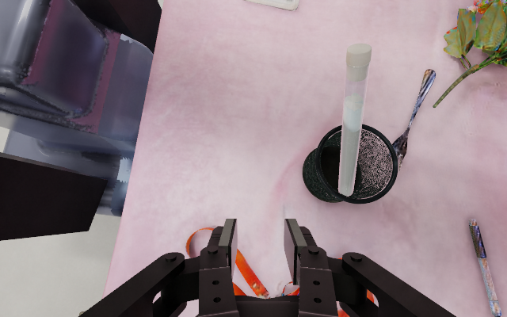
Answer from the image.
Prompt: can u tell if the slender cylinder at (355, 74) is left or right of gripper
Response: Right

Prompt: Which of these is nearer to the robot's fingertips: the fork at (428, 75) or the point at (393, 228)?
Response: The point at (393, 228)

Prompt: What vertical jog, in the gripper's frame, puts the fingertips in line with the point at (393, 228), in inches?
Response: Down 3.5 inches

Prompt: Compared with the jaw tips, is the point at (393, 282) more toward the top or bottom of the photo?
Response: Bottom

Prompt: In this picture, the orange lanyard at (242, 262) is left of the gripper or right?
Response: Left

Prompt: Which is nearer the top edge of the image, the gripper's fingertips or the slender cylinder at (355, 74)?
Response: The slender cylinder at (355, 74)

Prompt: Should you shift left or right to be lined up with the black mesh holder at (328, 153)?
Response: Right

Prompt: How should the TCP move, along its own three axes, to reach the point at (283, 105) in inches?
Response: Right 1.6 inches, then up 3.2 inches, then forward 10.5 inches

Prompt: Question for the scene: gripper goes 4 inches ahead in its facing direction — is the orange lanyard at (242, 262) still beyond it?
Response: Yep

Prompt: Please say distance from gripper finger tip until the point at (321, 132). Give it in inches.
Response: 10.7 inches

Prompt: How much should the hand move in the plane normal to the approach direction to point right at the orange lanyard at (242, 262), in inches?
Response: Left 0.8 inches, then down 5.1 inches

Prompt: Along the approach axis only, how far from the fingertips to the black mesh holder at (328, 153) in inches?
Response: 9.2 inches

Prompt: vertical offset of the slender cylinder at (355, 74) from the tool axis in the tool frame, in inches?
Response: Up 4.3 inches

